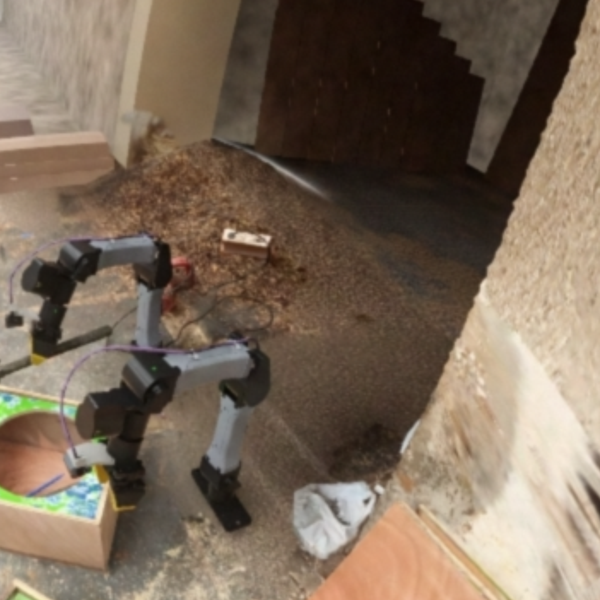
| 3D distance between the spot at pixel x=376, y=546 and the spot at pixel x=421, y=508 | 0.102 meters |
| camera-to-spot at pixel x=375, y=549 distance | 0.837 meters |
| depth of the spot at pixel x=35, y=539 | 0.918 meters |
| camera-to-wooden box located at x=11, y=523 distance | 0.893 meters |
